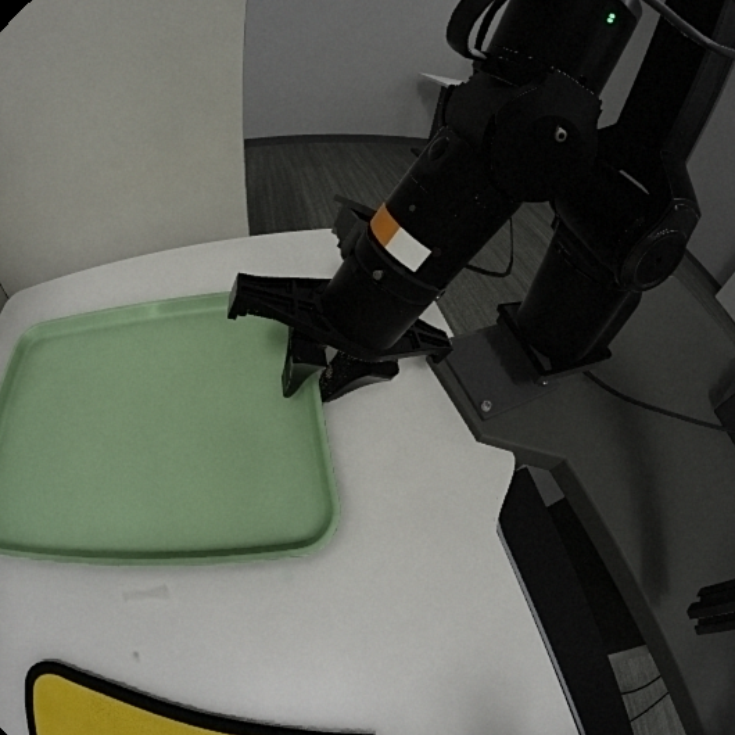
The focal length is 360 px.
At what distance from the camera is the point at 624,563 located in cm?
22.2

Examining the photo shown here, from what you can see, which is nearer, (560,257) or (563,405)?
(560,257)

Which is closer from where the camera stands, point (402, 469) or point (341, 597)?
point (341, 597)

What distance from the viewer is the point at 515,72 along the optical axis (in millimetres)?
103

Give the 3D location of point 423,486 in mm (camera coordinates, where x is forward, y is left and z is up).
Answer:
(268, -44, -93)

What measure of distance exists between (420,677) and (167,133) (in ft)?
1.80

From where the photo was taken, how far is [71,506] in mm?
208

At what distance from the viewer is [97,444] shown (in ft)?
0.80

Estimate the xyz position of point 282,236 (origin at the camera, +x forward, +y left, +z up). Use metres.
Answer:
(0.443, 0.113, 0.173)

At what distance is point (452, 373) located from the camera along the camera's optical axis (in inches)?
12.67

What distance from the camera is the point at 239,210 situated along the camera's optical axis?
1.328 ft

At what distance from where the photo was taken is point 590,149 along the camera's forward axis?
0.12 metres

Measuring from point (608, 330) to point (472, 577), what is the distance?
0.23m

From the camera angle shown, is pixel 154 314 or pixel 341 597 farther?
pixel 154 314

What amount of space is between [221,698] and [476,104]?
368mm

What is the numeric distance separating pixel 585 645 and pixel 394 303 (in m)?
0.34

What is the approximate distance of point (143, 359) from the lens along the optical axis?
0.30m

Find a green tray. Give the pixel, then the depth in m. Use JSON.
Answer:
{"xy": [133, 390], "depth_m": 0.281}
